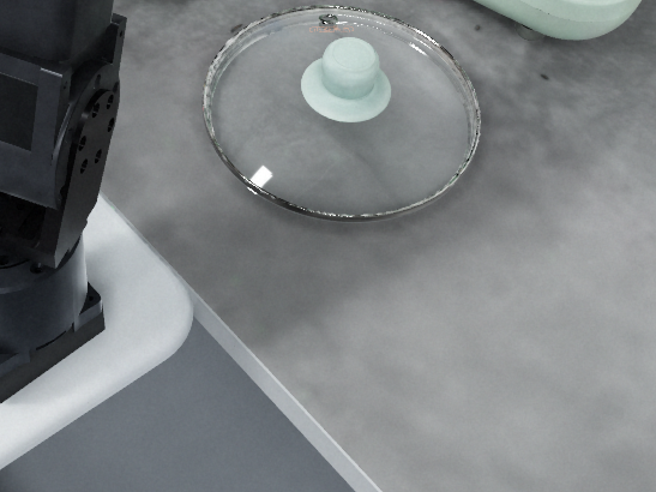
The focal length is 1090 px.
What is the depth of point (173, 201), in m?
0.567
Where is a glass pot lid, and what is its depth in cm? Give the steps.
Pixel: (289, 120)
Endpoints: (205, 80), (477, 148)
Size in pixels = √((477 - 205)² + (148 - 80)²) = 280 px
True size ≈ 15.5 cm
Depth = focal length · true size / size in pixels = 1090 · 15.5 / 280 = 60.3 cm
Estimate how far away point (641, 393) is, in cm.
53.3
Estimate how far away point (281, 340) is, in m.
0.527
